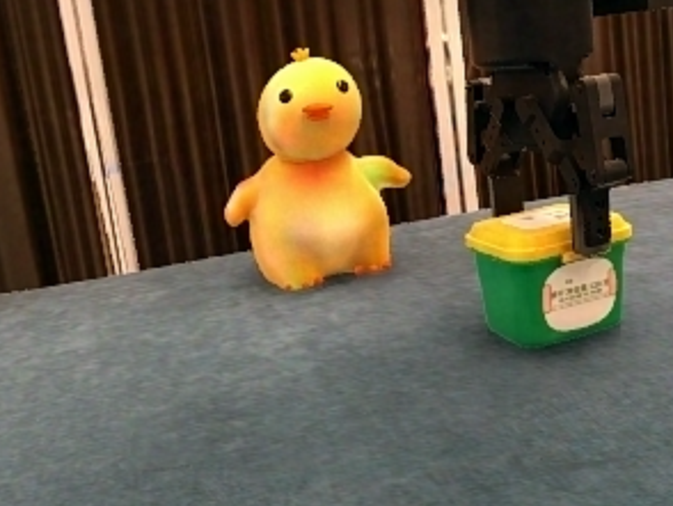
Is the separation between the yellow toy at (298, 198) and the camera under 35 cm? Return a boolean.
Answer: false
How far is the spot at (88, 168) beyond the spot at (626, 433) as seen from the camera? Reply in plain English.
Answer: 83.3 cm more distance.
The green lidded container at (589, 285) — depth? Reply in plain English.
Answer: The green lidded container at (589, 285) sits about 50.4 cm away.
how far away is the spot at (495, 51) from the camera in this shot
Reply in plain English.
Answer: Maybe 46.9 cm.
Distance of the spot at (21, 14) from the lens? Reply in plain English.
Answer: The camera is 114.7 cm from the spot at (21, 14).
